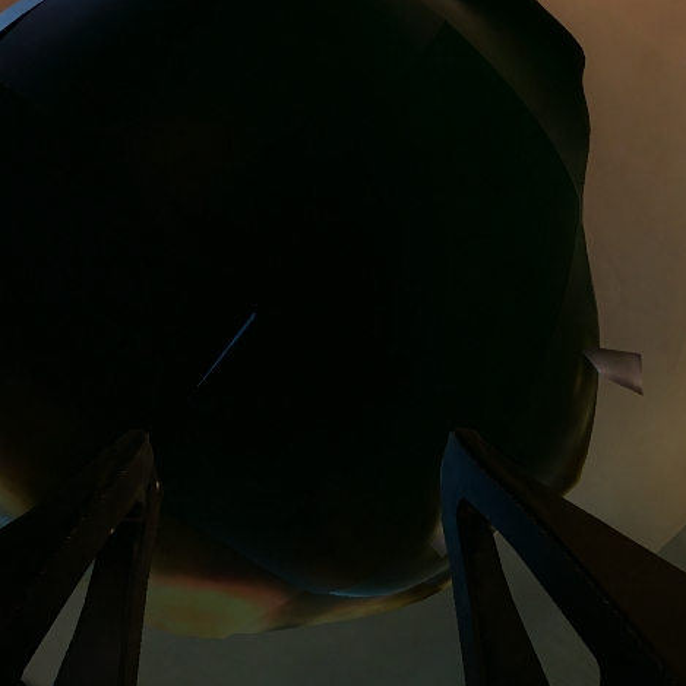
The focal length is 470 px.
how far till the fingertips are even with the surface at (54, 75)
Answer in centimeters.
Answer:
About 3.4 cm.
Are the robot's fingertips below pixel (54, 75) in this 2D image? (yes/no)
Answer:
Yes.
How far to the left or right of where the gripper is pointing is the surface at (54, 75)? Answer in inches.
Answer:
Roughly 2.1 in left.
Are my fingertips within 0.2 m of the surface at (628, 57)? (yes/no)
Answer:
no
